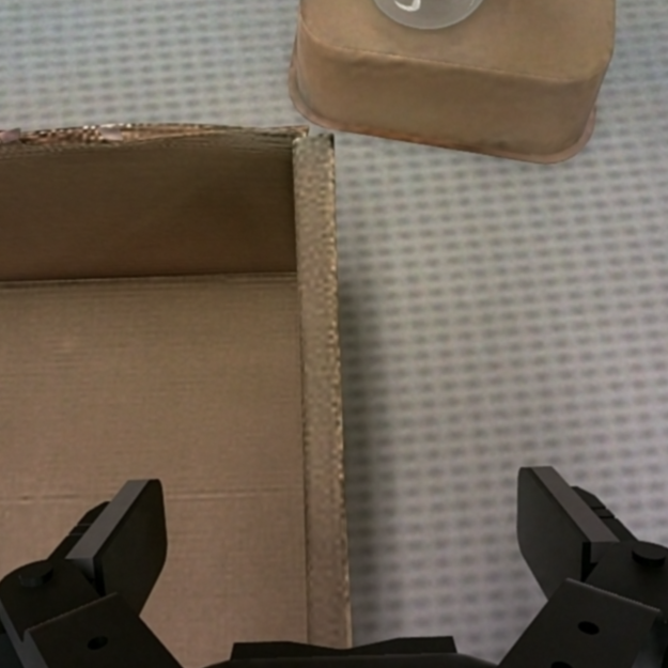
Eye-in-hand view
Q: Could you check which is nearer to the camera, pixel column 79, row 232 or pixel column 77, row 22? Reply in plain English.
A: Pixel column 79, row 232 is in front.
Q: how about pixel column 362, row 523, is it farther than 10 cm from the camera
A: yes
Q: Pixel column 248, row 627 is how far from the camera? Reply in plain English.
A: I'd estimate 26 cm.
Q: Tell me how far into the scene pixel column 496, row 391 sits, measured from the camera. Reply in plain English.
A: Maybe 29 cm.
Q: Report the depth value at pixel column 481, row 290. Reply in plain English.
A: It's 30 cm away.
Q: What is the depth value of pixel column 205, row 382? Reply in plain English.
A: Pixel column 205, row 382 sits about 29 cm away.
